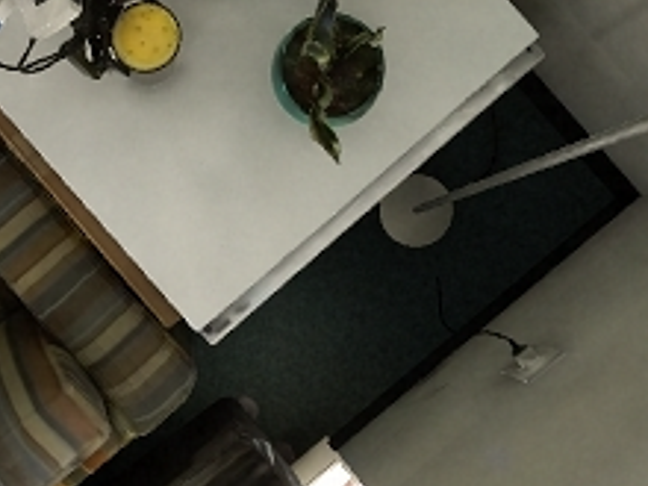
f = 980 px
**So how far away from us is the candle at pixel [134, 36] in this picture?
A. 4.3 meters
B. 2.3 meters
C. 8.2 meters
D. 1.2 meters**
D

**How do the point at [293, 313] and the point at [54, 278] compare, which is closer to the camera?
A. the point at [54, 278]
B. the point at [293, 313]**
A

**Judging from the image, how far is the point at [54, 278] from the candle at pixel [134, 36]?
A. 0.2 meters
B. 0.7 meters
C. 0.4 meters**
C

**For this image, determine the depth of the snake plant at pixel [310, 60].
A. 1.2 meters
B. 1.9 meters**
A

**camera to the point at [60, 413] distance pls
A. 0.6 meters
B. 0.3 meters
C. 1.2 meters**
C

**Give me the range from the camera to the point at [343, 372].
A. 4.4 meters
B. 9.6 meters
C. 2.0 meters**
C

**How far do you reckon the snake plant at pixel [310, 60] is from the point at [561, 116]?
A. 0.9 meters
B. 1.8 meters
C. 3.5 meters
D. 0.5 meters**
A

**How far off is the point at [148, 293] from whoever took this picture?
A. 0.7 meters
B. 1.3 meters**
B

